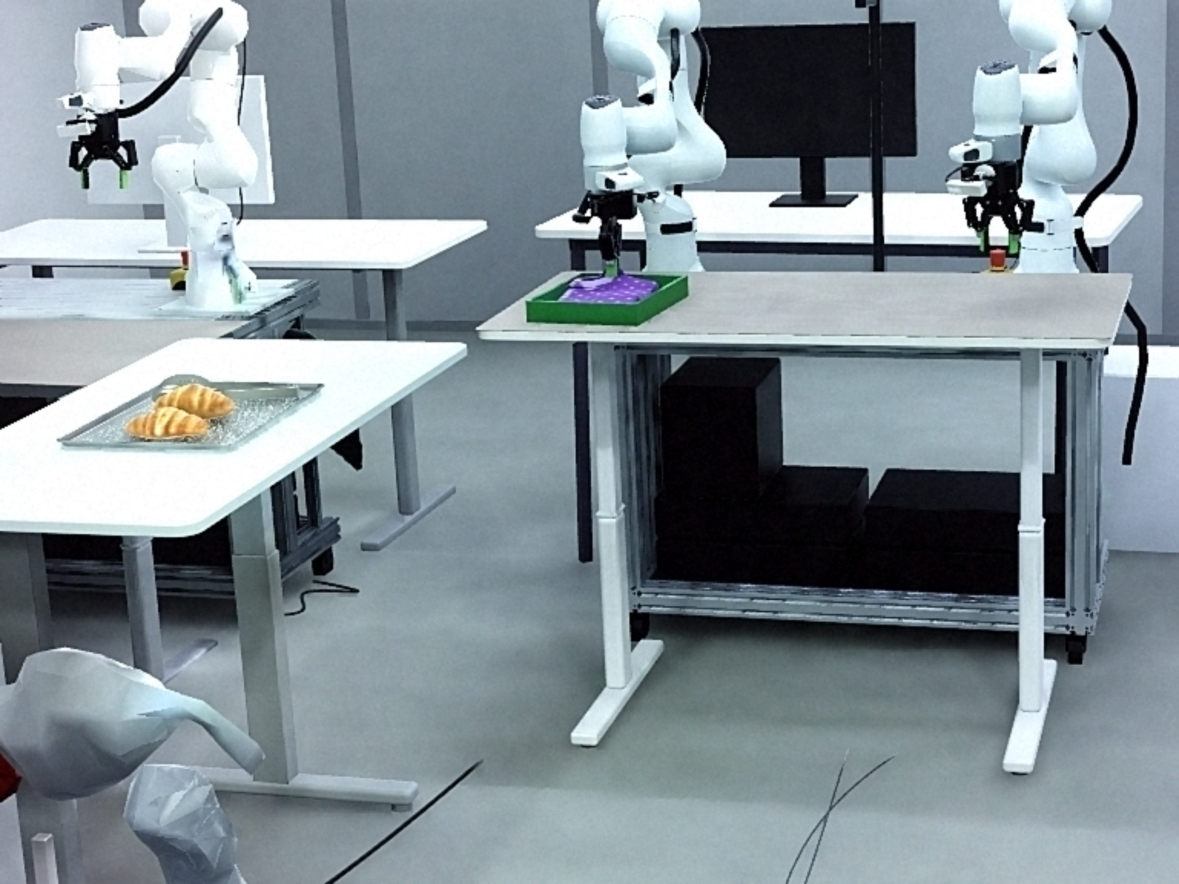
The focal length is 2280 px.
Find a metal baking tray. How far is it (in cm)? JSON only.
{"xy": [135, 402], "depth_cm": 390.7}
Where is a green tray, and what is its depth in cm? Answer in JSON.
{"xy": [673, 290], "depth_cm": 450.9}
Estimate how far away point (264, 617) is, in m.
4.29
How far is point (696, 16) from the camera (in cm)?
482.2
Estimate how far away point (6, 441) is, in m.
3.72
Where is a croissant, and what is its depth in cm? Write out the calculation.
Position in the image: (155, 421)
Endpoints: (128, 422), (207, 422)
Size in pixels = 207 − 128 = 79 px
Real size ≈ 13.5 cm
Depth = focal length × real size ÷ size in pixels = 2280 × 13.5 ÷ 79 = 389.6 cm
